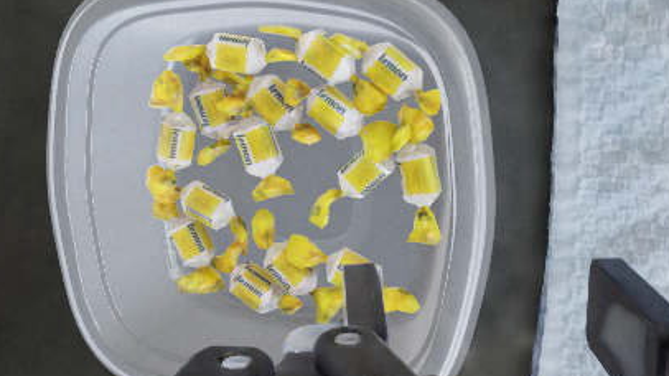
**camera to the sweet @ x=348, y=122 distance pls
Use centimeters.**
28.4 cm

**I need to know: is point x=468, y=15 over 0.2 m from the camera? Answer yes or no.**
yes

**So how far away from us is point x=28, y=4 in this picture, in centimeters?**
33.3 cm

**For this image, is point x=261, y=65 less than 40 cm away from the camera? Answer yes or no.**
yes

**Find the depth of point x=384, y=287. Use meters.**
0.302 m

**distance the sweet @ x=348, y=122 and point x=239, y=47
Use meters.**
0.055 m

